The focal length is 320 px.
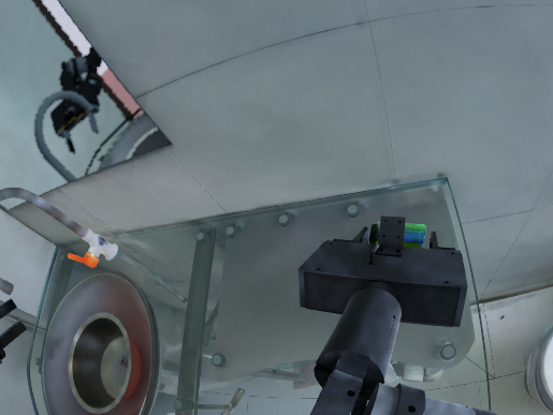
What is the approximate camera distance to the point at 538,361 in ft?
1.732

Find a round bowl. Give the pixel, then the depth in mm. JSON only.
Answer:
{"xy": [103, 325], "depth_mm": 637}

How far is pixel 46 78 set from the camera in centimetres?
32.5

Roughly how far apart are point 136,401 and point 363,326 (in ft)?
2.003

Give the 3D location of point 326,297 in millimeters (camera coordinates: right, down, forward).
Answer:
(47, 86, 292)

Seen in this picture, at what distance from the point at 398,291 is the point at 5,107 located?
1.923ft

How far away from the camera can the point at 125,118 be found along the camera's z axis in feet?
1.280

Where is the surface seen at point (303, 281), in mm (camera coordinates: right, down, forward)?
(25, 71, 300)

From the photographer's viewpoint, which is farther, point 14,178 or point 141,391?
point 141,391

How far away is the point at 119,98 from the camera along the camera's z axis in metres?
0.360

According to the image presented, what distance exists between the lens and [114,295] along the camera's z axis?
2.177 ft

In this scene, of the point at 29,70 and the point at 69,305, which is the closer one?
the point at 29,70

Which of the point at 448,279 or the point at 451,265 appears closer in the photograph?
the point at 448,279

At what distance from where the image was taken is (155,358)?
18.88 inches

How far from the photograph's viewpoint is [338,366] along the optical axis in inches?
6.58

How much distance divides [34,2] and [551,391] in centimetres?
112.0

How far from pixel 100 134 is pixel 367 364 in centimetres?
44.6

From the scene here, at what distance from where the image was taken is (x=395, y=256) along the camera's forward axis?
304 mm
